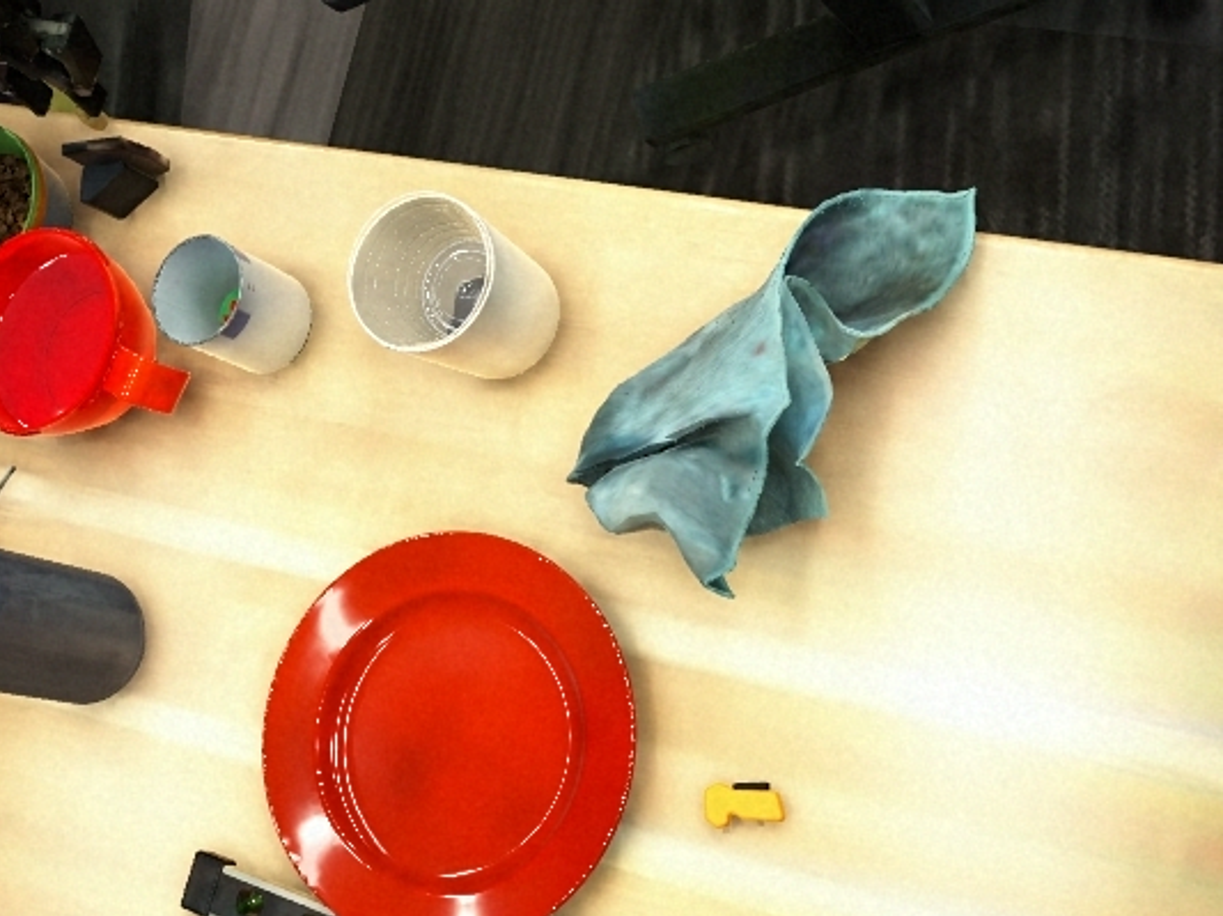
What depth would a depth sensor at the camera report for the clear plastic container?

4.7 ft

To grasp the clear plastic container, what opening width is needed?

0.3 ft

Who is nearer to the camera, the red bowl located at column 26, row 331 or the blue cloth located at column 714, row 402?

The blue cloth

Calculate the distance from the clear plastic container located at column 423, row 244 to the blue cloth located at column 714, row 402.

0.8 ft

